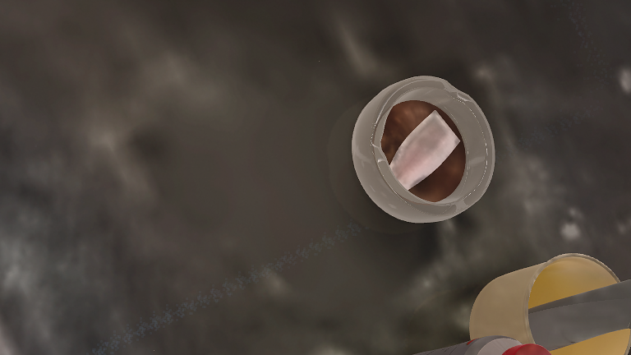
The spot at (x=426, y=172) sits 4.7 ft from the camera.
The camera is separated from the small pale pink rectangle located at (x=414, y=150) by 4.7 ft.
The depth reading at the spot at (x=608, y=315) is 4.4 ft.
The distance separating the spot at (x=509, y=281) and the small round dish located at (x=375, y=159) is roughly 0.4 ft.
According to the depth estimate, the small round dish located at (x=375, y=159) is 4.5 ft from the camera.
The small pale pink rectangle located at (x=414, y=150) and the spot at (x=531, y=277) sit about 0.4 ft from each other.
